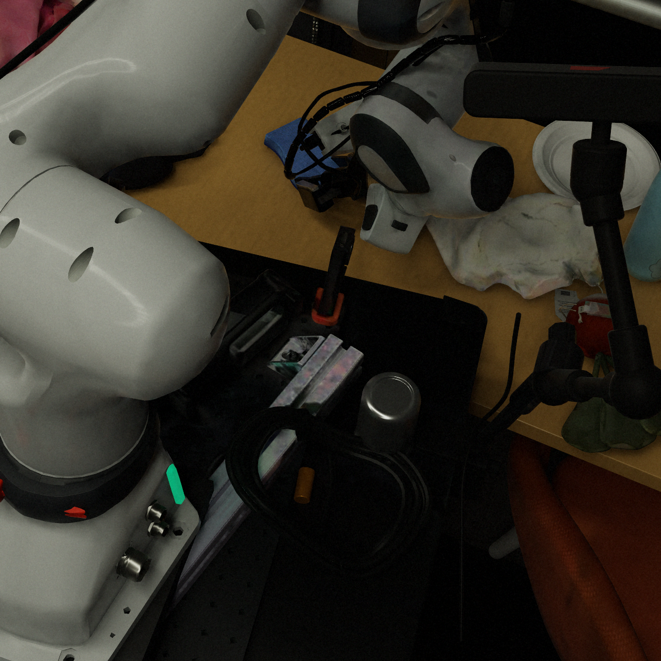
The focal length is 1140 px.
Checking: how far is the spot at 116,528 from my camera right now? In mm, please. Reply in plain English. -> 853 millimeters, roughly.
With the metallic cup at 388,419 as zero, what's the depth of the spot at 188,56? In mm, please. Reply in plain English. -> My estimate is -339 millimeters.
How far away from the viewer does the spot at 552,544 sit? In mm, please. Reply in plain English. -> The camera is 1318 millimeters from the spot at 552,544.
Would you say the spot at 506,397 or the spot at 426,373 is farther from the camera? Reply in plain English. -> The spot at 426,373 sits farther back.
